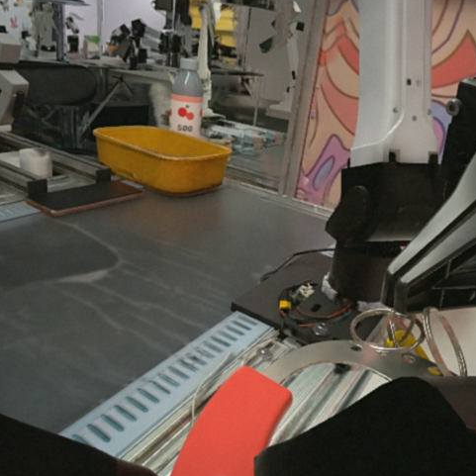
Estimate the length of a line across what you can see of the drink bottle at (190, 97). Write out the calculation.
True size ≈ 6.2 cm
Endpoints: (171, 96), (202, 99)
Size in the image = √((202 - 171)² + (99 - 96)²) = 31 px
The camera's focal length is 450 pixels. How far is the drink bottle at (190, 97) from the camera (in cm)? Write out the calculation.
Depth = focal length · true size / size in the image = 450 · 6.2 / 31 = 90.0 cm
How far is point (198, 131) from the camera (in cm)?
91.8
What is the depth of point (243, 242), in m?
0.598
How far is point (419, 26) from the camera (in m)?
0.372
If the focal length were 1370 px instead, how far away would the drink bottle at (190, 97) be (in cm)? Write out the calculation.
Depth = focal length · true size / size in the image = 1370 · 6.2 / 31 = 274.0 cm
